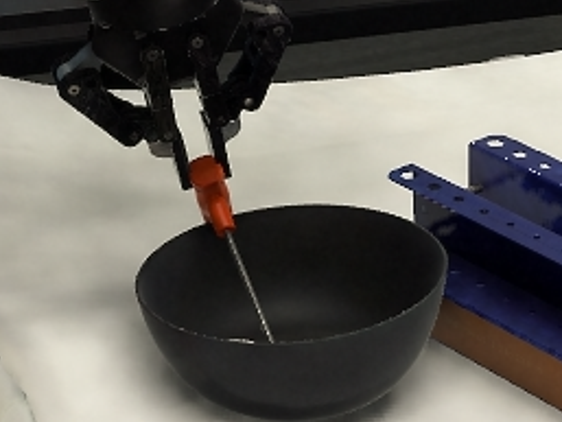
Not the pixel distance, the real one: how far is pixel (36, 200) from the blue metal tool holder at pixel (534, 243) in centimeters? 36 cm
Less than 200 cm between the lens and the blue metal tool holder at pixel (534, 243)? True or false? true
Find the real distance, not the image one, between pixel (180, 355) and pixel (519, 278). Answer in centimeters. 21 cm
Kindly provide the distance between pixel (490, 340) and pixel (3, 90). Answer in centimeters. 44 cm
